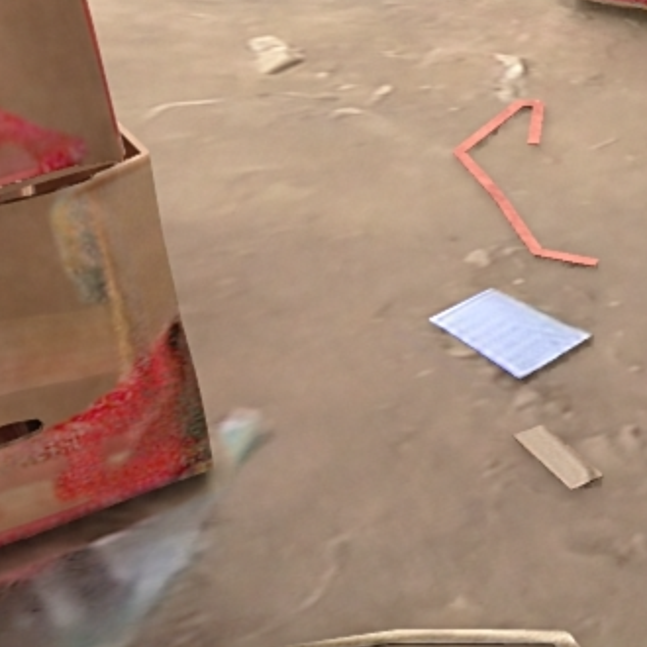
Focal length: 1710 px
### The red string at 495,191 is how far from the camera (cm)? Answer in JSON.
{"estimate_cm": 141.6}

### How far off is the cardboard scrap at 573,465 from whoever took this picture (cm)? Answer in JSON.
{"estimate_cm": 113.7}

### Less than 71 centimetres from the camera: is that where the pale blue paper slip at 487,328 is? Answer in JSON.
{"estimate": false}

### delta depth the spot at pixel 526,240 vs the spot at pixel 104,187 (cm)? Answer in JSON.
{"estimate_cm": 34.4}

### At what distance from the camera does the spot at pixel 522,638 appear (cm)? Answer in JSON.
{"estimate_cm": 102.3}

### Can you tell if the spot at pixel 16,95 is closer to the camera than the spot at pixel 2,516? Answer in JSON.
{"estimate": true}

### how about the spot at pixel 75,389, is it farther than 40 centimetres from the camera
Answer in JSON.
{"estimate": true}

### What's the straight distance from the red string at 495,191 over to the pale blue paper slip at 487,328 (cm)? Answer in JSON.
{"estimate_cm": 18.9}

